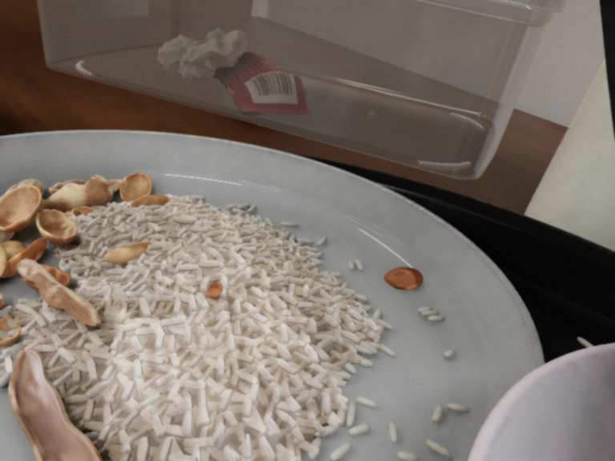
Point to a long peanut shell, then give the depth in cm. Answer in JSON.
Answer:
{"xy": [30, 398], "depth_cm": 12.0}

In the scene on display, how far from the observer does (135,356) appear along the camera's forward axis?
13.0 centimetres

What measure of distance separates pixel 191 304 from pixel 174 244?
0.118ft

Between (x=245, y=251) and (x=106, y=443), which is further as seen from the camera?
(x=245, y=251)

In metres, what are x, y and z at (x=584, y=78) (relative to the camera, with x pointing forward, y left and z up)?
(0.474, -0.223, 0.123)

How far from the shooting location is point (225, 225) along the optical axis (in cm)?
18.0

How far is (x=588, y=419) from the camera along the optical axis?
0.099 metres

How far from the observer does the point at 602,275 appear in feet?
0.659

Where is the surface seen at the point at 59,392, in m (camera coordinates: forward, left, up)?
(0.123, 0.052, -0.034)

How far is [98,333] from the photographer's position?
0.436ft

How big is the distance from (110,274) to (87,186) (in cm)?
4.7

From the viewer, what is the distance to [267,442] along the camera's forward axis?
11.8cm

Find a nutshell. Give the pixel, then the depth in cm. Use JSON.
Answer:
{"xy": [57, 229], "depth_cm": 18.1}

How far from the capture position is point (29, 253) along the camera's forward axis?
0.163 meters

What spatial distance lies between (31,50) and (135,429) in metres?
0.387

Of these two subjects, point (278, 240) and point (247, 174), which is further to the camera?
point (247, 174)

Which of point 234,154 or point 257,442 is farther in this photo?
point 234,154

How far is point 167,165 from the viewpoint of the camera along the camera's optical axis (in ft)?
0.746
